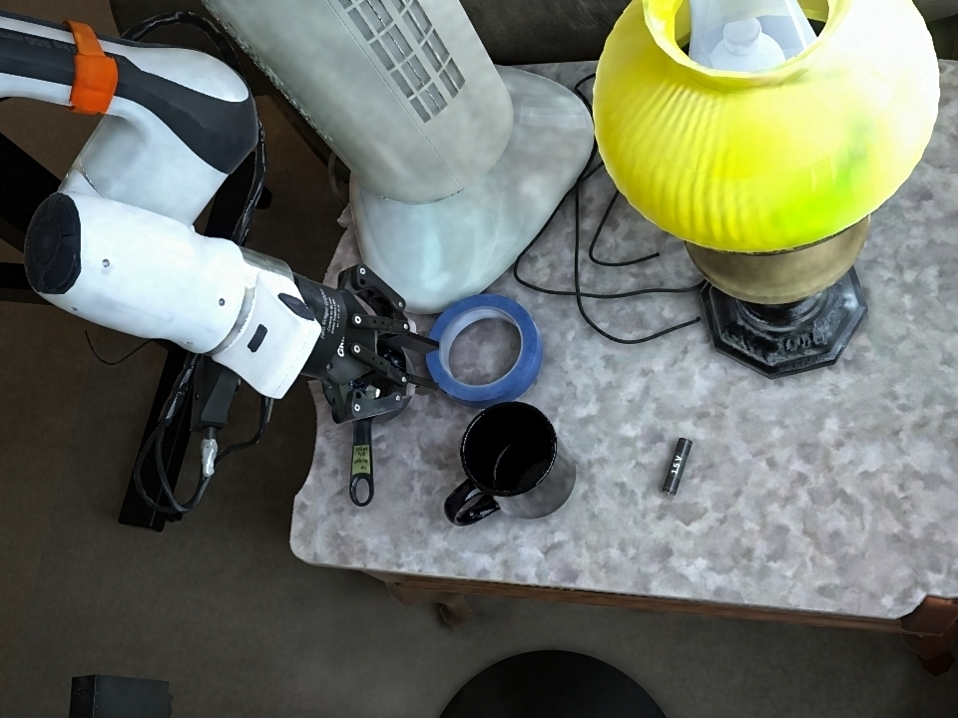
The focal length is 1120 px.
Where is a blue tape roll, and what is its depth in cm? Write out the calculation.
Pixel: (461, 310)
Edge pixels: (444, 391), (525, 310)
Size in pixels = √((525 − 444)² + (391 − 310)²) = 115 px
Physical size ≈ 10.6 cm
Distance = focal length × physical size / size in pixels = 1120 × 10.6 / 115 = 103.2 cm
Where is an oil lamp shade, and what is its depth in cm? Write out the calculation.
Pixel: (756, 181)
Edge pixels: (594, 126), (933, 126)
Size in pixels = 933 − 594 = 339 px
Physical size ≈ 19.3 cm
Distance = focal length × physical size / size in pixels = 1120 × 19.3 / 339 = 63.8 cm
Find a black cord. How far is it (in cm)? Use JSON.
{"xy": [579, 182], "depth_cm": 108.6}
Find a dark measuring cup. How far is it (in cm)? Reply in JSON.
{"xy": [362, 429], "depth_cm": 102.5}
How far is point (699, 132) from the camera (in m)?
0.626
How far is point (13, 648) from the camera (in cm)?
172.2
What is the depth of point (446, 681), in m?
1.521
